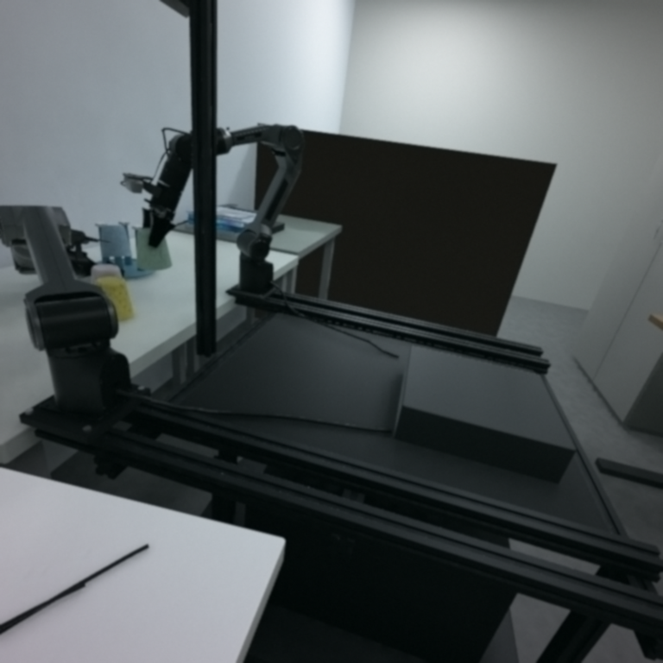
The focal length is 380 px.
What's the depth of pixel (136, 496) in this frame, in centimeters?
130.6 centimeters
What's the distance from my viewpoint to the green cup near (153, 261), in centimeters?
88.2 centimeters
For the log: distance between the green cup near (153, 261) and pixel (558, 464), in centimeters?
89.3 centimeters
